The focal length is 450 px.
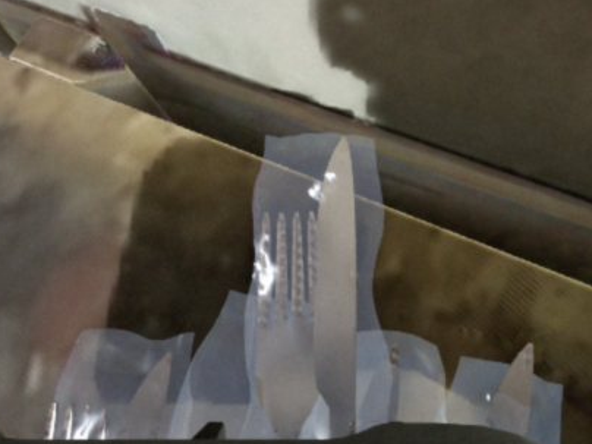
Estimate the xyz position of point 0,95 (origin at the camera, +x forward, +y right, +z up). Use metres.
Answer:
(0.190, -0.119, 0.052)

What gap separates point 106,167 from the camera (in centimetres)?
17.9

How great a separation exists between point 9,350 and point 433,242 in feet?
0.493

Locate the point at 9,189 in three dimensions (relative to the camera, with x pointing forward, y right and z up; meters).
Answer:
(0.180, -0.107, 0.013)

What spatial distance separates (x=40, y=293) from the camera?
170 mm

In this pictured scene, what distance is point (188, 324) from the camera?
6.41 inches

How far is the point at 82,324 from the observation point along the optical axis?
0.546ft

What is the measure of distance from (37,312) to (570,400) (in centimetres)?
18.2

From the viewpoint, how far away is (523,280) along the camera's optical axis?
155 mm

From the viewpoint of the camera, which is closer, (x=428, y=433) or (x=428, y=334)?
(x=428, y=433)

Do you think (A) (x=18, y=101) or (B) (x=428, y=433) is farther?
(A) (x=18, y=101)

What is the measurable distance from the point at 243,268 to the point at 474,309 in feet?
0.269

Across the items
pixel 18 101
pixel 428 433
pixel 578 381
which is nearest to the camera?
pixel 428 433

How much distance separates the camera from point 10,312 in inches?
6.67

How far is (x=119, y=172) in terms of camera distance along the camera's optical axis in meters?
0.178

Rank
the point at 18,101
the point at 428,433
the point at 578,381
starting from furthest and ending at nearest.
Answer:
the point at 18,101
the point at 578,381
the point at 428,433

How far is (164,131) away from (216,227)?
45 mm

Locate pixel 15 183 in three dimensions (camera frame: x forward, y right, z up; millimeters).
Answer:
(180, -106, 16)

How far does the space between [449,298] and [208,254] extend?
0.087 metres

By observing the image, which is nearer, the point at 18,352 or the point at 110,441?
the point at 110,441

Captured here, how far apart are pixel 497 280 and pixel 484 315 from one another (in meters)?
0.013

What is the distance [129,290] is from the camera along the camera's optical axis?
0.549 feet

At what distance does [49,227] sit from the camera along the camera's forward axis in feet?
0.575
